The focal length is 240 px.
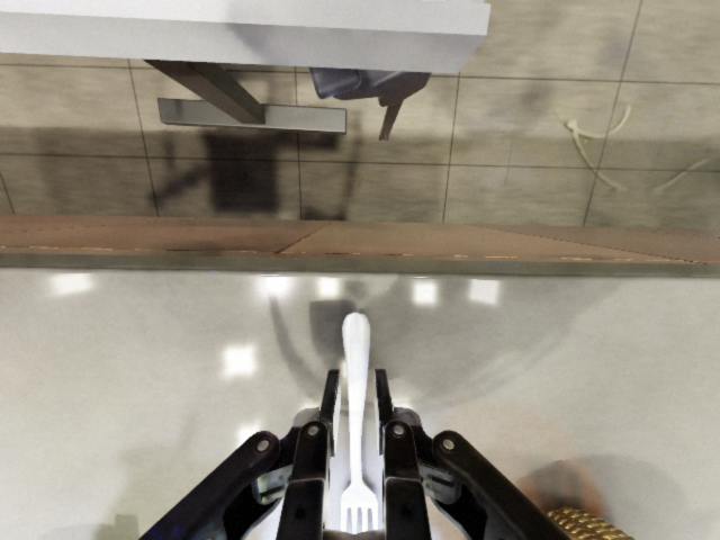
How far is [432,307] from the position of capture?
0.461 ft

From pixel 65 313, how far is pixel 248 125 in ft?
2.68

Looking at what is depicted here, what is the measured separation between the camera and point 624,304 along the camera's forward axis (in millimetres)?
140

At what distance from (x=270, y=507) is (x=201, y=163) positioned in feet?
3.88

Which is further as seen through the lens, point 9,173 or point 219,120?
point 9,173

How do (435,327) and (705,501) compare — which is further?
(705,501)

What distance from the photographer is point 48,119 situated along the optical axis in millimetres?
922

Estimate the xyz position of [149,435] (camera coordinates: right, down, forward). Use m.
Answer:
(-0.146, 0.115, 0.165)

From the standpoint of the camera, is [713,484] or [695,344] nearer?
[695,344]

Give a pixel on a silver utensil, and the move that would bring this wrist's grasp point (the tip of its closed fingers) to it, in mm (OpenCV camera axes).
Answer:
(353,359), offset (-2, -13, 2)

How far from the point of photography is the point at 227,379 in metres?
0.15

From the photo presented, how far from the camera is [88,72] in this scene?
882mm

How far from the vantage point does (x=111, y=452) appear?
0.17 meters

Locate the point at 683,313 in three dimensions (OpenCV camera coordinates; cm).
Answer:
(19.3, 2.6, 14.2)

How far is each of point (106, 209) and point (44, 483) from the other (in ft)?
4.12

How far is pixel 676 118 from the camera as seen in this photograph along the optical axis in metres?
0.93

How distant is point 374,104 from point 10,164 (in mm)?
1483

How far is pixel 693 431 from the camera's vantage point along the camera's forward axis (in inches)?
6.49
